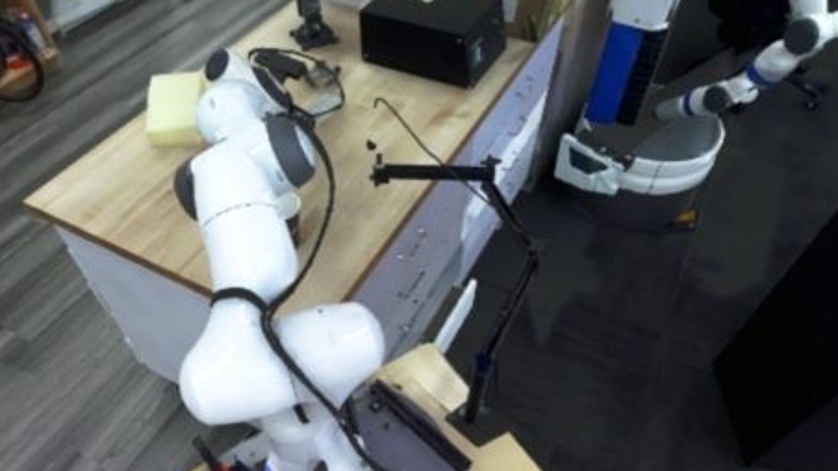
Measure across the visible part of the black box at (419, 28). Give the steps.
Actual size ≈ 43.3 cm
Opposite edges: (359, 16), (505, 46)
Size in the image = √((505 - 359)² + (46 - 16)²) = 149 px
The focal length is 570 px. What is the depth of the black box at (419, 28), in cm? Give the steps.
Distance from the camera = focal length × actual size / size in the image = 570 × 43.3 / 149 = 165.6 cm
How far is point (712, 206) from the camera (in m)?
2.525
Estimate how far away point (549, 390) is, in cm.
199.0
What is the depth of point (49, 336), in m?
2.182
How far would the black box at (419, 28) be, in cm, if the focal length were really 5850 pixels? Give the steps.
Distance from the camera = focal length × actual size / size in the image = 5850 × 43.3 / 149 = 1700.0 cm
